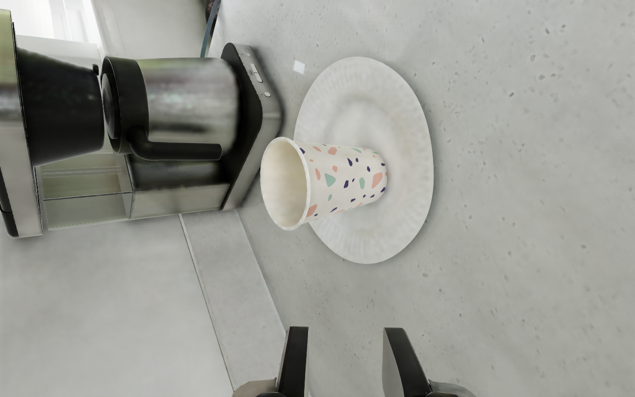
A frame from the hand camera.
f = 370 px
Give the depth of the steel coffee carafe relative to the camera. Answer: 51.5 centimeters from the camera.
From this photo, how wide is the speckled paper cup? Answer: Roughly 7.3 centimeters.
The speckled paper cup, length end to end? Answer: 12.7 centimeters end to end.
Give me the range from the camera to the speckled paper cup. Answer: 34.1 centimeters from the camera.
